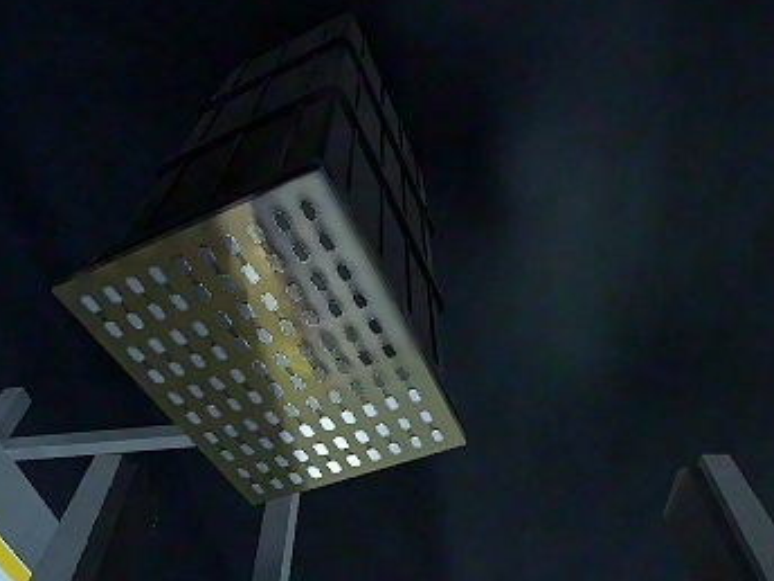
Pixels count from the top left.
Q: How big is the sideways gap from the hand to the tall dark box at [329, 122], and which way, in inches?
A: left 1.7 inches
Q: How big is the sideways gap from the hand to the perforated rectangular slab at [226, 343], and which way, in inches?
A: left 4.9 inches
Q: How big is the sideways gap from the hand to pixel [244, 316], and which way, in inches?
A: left 4.2 inches
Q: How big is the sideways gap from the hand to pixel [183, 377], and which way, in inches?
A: left 6.5 inches
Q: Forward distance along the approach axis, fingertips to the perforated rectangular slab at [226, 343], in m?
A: 0.316 metres
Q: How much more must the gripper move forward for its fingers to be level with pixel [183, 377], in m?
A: 0.317 metres
